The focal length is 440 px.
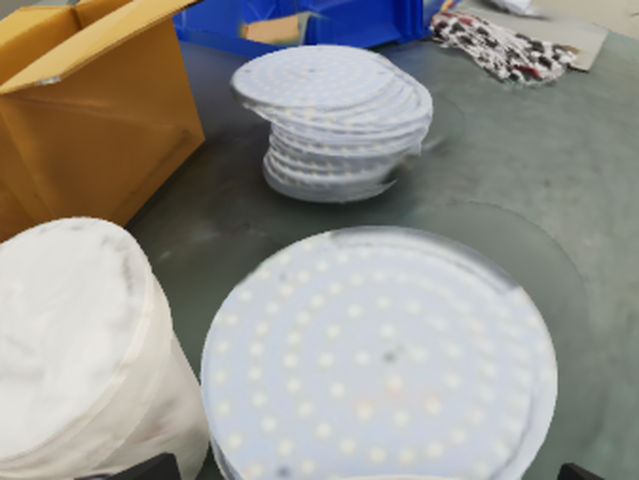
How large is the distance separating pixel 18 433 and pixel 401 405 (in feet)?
0.366

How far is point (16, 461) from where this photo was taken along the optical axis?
96 millimetres

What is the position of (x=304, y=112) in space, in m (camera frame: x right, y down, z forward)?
(-0.009, -0.073, 0.247)

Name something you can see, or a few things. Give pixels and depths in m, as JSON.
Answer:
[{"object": "led discs", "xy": [353, 124], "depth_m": 0.252}, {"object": "open cardboard box", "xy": [82, 110], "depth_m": 0.260}, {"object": "led disc", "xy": [469, 363], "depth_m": 0.122}]

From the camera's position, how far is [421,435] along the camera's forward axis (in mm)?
107

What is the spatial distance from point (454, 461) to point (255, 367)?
63mm

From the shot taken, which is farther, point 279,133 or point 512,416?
point 279,133

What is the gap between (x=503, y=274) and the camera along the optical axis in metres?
0.146

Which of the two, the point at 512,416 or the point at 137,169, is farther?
the point at 137,169

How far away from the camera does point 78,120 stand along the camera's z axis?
0.258 metres

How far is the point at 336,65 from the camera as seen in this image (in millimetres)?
288

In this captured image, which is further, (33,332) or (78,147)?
(78,147)

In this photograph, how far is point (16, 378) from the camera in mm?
114

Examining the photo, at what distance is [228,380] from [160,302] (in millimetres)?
50

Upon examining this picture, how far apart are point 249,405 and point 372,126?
0.604 feet

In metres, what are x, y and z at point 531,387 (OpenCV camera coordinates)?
(0.061, 0.042, 0.113)

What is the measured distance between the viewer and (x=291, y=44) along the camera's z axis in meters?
0.487

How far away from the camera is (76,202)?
270 millimetres
